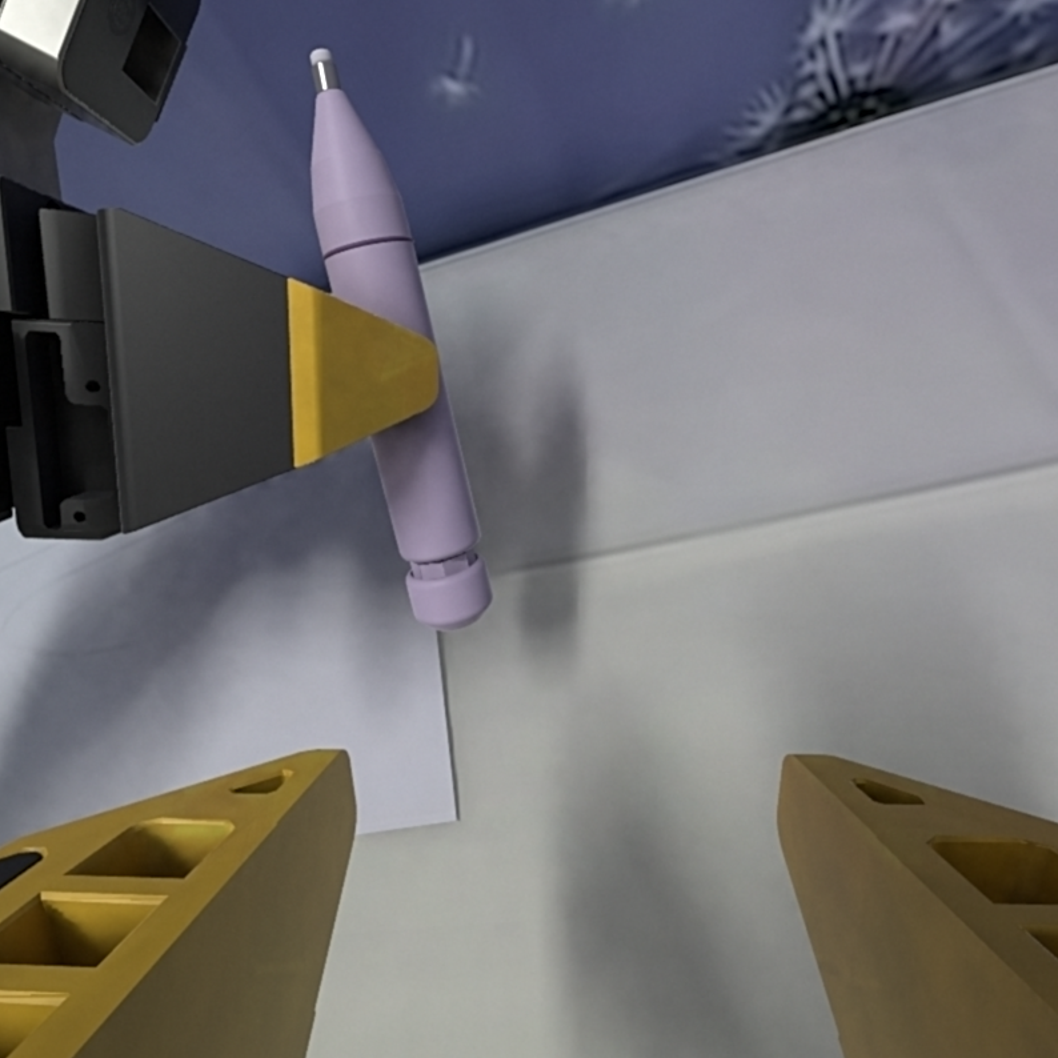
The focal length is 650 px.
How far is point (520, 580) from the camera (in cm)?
24.6
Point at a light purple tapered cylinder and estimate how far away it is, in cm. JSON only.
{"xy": [352, 185], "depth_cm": 14.6}
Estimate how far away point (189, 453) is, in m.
0.124
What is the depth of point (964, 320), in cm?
24.8
